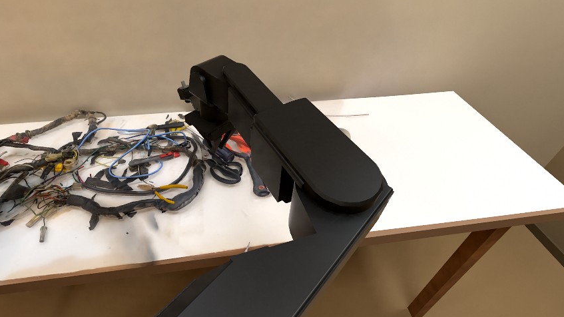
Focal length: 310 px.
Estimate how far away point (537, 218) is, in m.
0.702
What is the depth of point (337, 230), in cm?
29.1
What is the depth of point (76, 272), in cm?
58.2
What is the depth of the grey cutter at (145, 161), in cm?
77.8
